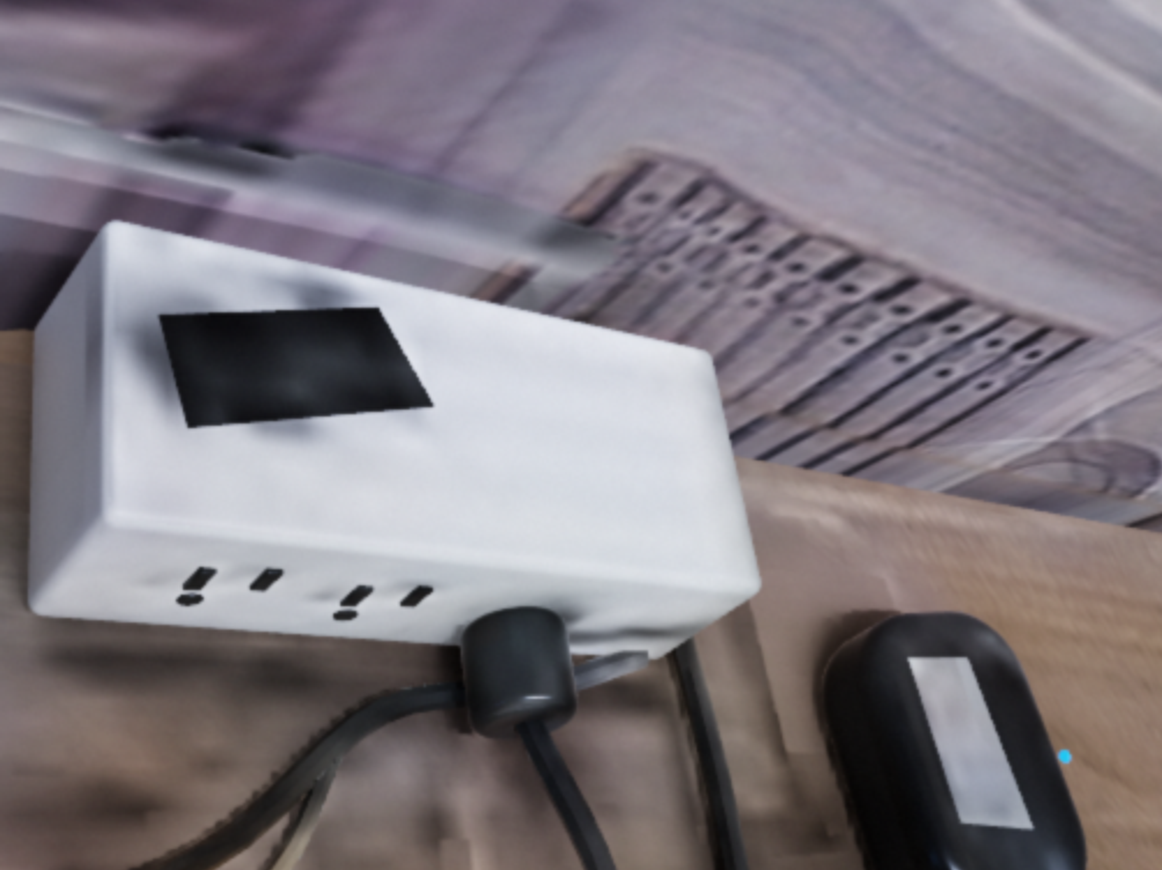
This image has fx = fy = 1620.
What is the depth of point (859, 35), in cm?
31.9
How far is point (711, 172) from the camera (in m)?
0.357
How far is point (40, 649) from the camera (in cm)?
28.8
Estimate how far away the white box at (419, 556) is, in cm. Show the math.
Real size: about 14.3 cm
Edges: (27, 556), (754, 556)
Apparent size = 754 - 27 = 727 px
Depth = focal length * real size / apparent size = 1620 * 14.3 / 727 = 31.9 cm
